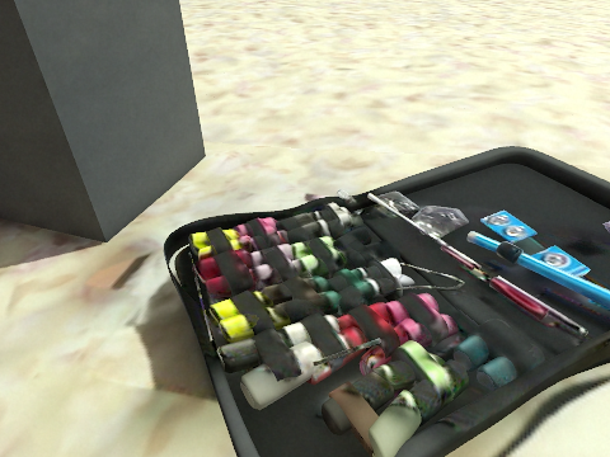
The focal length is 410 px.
1. The black open sewing kit @ 414,317 — depth? A rough figure will do. Answer in a sentence.
I'd say 19 cm.
2. i need the depth for the surface at 601,376
A rough figure will do. Answer in a sentence.
I'd estimate 18 cm.
3. Depth check: which is nearer the camera, the surface at 207,281 or the surface at 158,53? Answer in a sentence.
I'd say the surface at 207,281.
4. Could you work out the distance between the black open sewing kit @ 414,317 and the surface at 158,53? A rough figure will do. Tell me briefly.
Around 27 cm, point to point.
